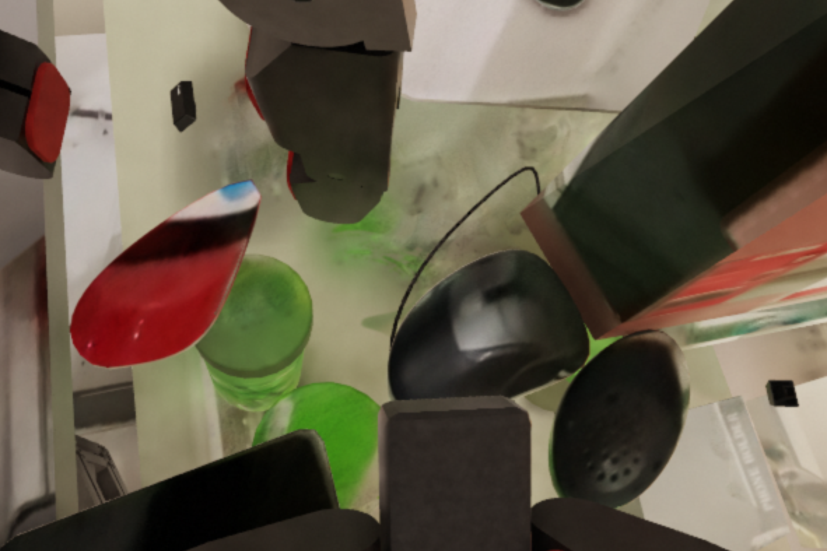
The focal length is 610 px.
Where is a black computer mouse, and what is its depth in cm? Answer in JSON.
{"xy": [517, 341], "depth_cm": 36.6}
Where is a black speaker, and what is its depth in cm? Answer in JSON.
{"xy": [640, 432], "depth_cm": 36.6}
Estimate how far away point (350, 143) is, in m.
0.179
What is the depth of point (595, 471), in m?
0.356
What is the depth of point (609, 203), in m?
0.339
